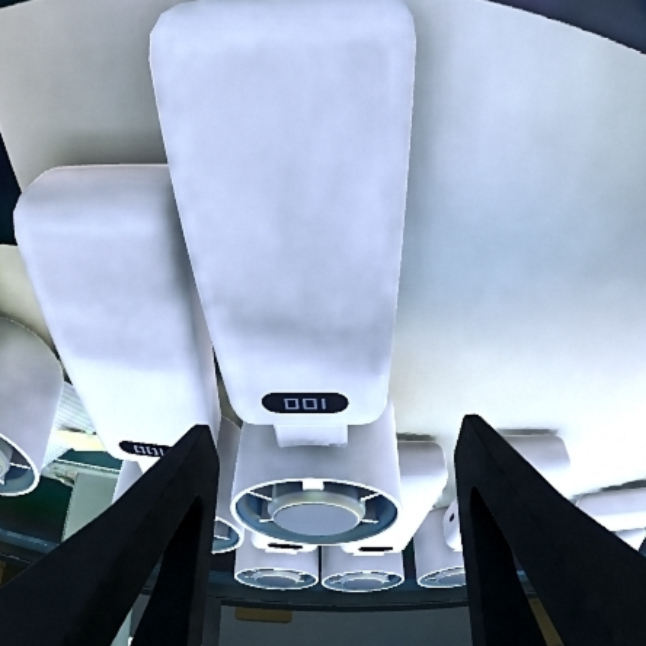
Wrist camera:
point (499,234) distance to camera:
4.4 in
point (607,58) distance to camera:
2.8 in
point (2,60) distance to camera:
2.9 in
